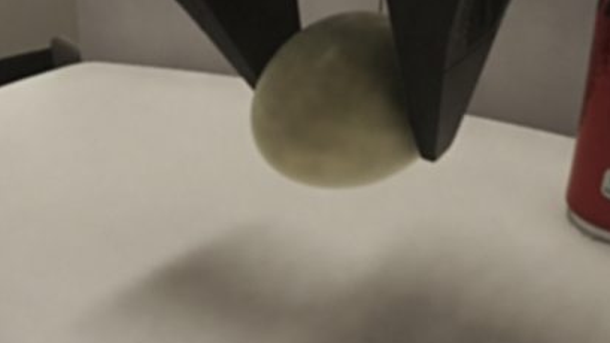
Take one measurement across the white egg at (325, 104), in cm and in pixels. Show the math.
True size: about 4.3 cm
Opposite edges: (308, 25), (345, 190)
Size in the image = sqrt((345 - 308)^2 + (190 - 25)^2) = 169 px
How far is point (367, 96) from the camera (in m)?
0.120
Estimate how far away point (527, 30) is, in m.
0.352
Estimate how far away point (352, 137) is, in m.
0.121
